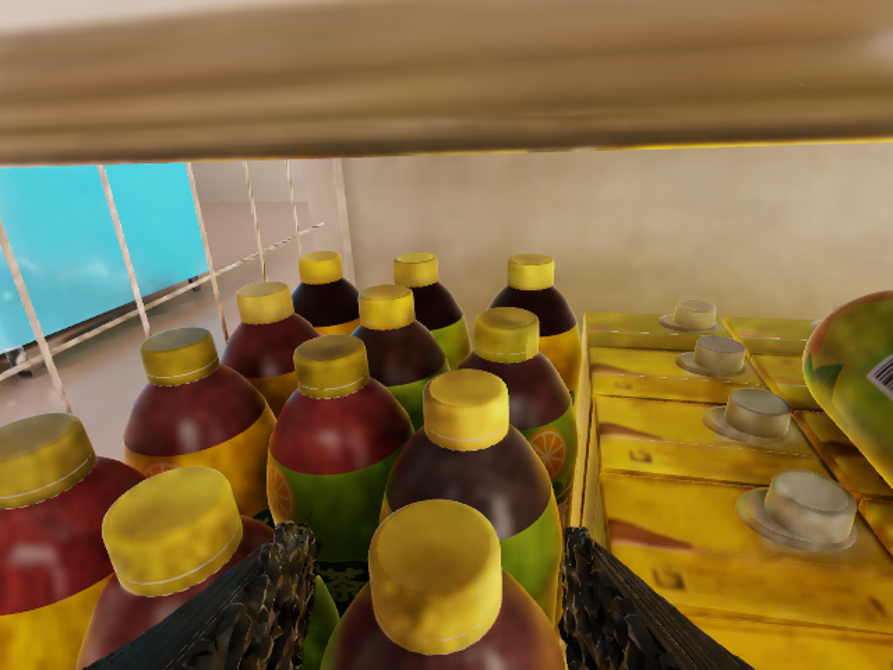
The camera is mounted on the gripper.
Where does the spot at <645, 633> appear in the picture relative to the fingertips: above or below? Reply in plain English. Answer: The spot at <645, 633> appears below the fingertips in the picture.
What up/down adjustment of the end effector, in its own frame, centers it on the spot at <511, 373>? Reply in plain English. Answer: The gripper's vertical error to the spot at <511, 373>, expressed in its own frame, is 2.8 centimetres down.
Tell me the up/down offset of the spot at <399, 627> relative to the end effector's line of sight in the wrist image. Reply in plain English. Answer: The gripper-frame vertical offset from the gripper line to the spot at <399, 627> comes out to 2.6 centimetres down.
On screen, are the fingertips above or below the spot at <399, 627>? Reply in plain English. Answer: The fingertips appear above the spot at <399, 627> in the photo.
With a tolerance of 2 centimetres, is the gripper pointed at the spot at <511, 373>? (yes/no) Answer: No.
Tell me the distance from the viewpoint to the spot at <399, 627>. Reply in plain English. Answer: Judging by eye, the spot at <399, 627> is 10.8 centimetres from the camera.
